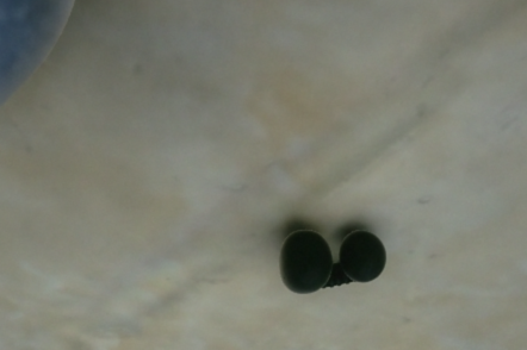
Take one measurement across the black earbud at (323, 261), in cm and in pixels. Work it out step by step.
True size ≈ 2.7 cm
Edges: (279, 261), (386, 261)
Size in pixels = 386 - 279 = 107 px
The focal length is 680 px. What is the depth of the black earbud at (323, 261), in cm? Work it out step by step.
Distance from the camera = focal length * true size / size in pixels = 680 * 2.7 / 107 = 17.2 cm
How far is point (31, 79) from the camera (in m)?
0.145
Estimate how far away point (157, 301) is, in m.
0.204
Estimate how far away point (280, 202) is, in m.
0.170
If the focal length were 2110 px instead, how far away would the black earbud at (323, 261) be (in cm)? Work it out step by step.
Distance from the camera = focal length * true size / size in pixels = 2110 * 2.7 / 107 = 53.2 cm
